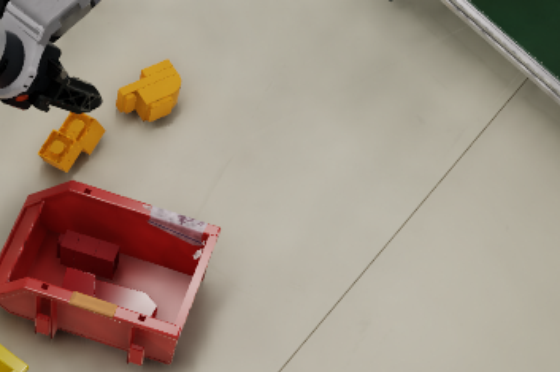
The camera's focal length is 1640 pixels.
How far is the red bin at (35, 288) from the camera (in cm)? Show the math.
Real span ~ 13.1 cm
Edge pixels: (76, 335), (121, 196)
Span in pixels = sqrt((121 - 76)**2 + (335 - 196)**2) = 146 px
Distance = focal length * real span / span in pixels = 1640 * 13.1 / 146 = 147.2 cm
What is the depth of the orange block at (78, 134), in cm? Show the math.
Real span ~ 6.3 cm
Edge pixels: (49, 164), (95, 118)
Span in pixels = sqrt((95 - 49)**2 + (164 - 118)**2) = 65 px
Distance = focal length * real span / span in pixels = 1640 * 6.3 / 65 = 159.0 cm
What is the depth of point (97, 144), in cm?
158.4
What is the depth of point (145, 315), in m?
1.406
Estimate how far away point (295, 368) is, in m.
1.484
